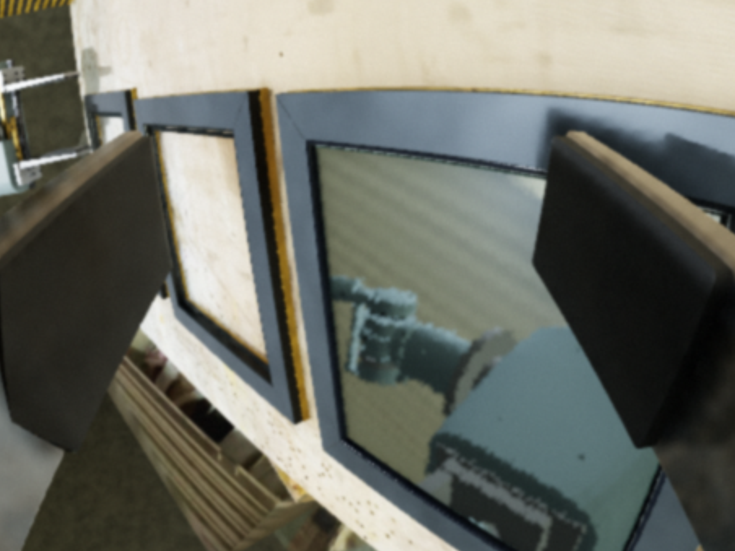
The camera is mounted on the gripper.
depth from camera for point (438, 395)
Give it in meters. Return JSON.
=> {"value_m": 0.203}
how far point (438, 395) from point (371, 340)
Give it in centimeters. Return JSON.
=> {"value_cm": 4.1}
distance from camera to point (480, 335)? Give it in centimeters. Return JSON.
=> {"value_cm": 17.4}
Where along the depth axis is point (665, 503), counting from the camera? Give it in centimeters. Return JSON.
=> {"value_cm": 12.8}
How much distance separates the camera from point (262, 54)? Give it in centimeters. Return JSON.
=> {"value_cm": 23.7}
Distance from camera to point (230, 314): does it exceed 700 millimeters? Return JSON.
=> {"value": false}
